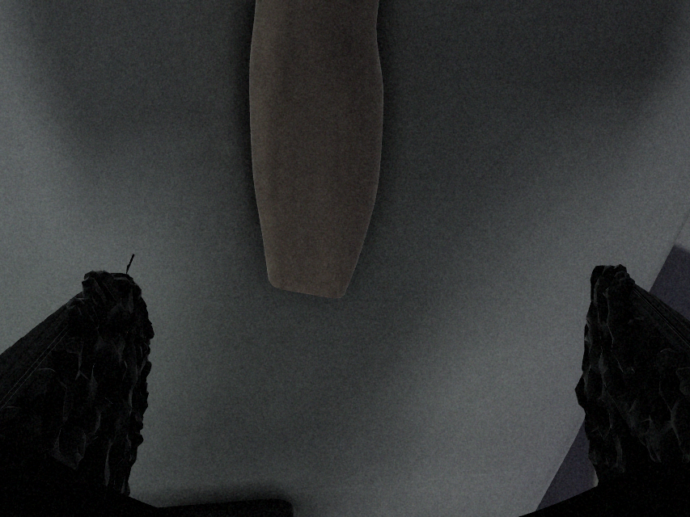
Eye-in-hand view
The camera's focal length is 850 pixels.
Give an estimate of the distance between the surface at (x=452, y=126) and the surface at (x=128, y=202). Reply in plain English.
I'd say 66 mm.
Am I right that the surface at (x=161, y=504) is closer to the camera than the surface at (x=543, y=131), or not? Write 1 for yes and 0 for no.
0
Okay, the surface at (x=387, y=317) versus the surface at (x=370, y=140): which one's closer to the camera? Reply in plain English.
Should be the surface at (x=370, y=140).
Does the surface at (x=128, y=202) or the surface at (x=428, y=514) sit farther from the camera? Reply in plain English.
The surface at (x=428, y=514) is further away.
